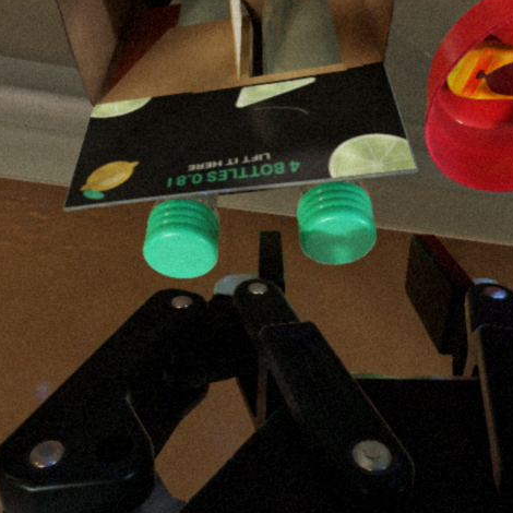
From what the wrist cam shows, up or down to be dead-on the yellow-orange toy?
up
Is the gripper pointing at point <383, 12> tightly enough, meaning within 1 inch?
No
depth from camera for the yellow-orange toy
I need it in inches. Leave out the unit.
11.0
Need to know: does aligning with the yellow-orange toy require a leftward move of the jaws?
No
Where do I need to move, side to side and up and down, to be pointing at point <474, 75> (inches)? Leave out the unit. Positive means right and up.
(+3.6, +1.6)
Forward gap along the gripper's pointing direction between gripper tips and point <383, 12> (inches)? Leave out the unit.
1.6
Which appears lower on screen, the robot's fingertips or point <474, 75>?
The robot's fingertips
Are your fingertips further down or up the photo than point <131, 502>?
Up
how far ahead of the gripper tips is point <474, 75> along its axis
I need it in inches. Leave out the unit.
5.8
